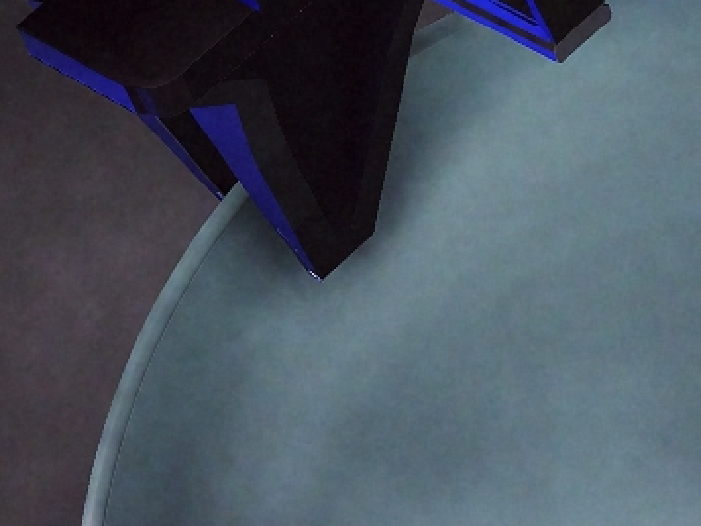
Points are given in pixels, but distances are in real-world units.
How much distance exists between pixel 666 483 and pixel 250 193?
0.239 feet

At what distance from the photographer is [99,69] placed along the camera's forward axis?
0.452 meters

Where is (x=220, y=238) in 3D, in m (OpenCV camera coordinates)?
(-0.017, -0.003, 0.516)

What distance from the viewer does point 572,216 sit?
544mm

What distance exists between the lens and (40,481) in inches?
23.88

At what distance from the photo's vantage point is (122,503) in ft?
1.663

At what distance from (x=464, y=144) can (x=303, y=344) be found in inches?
1.46

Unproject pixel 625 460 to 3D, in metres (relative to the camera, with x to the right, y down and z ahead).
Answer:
(0.038, 0.027, 0.533)

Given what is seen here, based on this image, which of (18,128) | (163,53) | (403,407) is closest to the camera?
(163,53)

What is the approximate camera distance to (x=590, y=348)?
0.538 m

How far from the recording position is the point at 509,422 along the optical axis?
534mm

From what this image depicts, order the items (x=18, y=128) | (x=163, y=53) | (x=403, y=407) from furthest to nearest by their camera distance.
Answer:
(x=18, y=128)
(x=403, y=407)
(x=163, y=53)

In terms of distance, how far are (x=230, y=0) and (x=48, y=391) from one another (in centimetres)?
17.1

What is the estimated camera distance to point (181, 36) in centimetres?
45.2

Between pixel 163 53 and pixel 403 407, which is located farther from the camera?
pixel 403 407

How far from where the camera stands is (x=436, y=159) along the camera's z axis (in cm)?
53.9

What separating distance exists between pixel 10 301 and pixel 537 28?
218mm

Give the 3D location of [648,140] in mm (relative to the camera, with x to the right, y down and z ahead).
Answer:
(43, -18, 547)

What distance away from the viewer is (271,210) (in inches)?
20.11

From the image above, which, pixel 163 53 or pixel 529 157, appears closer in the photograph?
pixel 163 53
